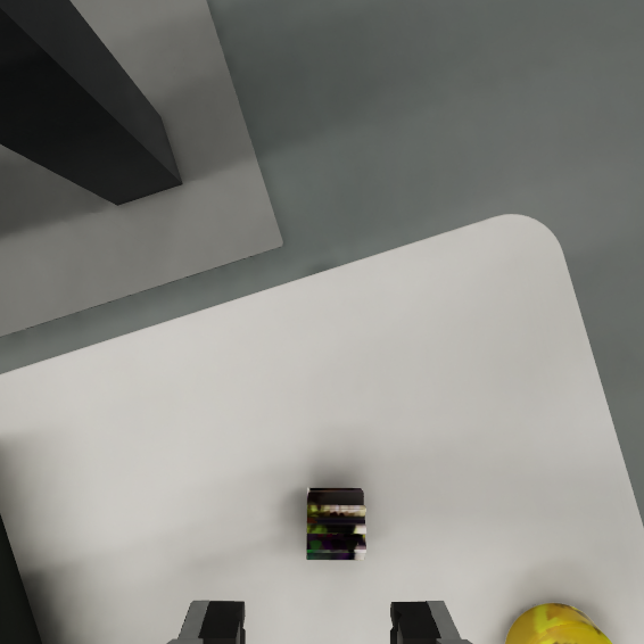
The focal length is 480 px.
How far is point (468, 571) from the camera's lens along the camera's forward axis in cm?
23.0

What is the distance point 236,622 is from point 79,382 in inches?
5.68

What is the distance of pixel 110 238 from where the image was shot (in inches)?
38.25

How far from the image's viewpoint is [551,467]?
0.753ft

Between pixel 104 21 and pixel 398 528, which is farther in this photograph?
pixel 104 21

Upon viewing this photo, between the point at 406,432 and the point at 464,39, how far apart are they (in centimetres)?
101.3

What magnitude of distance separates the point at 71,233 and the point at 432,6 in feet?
2.824

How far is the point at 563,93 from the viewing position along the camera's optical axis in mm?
999

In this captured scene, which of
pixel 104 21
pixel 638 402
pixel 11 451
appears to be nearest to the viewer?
pixel 11 451

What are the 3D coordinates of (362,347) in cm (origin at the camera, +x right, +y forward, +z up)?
(1.9, 22.5, -1.2)

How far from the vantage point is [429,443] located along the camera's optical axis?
0.228 metres

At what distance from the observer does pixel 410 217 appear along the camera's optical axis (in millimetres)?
998

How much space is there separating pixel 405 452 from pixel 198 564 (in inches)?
4.42

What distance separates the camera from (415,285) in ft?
0.739

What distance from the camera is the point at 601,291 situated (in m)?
1.013

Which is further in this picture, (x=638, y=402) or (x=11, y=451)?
(x=638, y=402)

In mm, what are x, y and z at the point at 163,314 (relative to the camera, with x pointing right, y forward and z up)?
(-329, 991, 15)
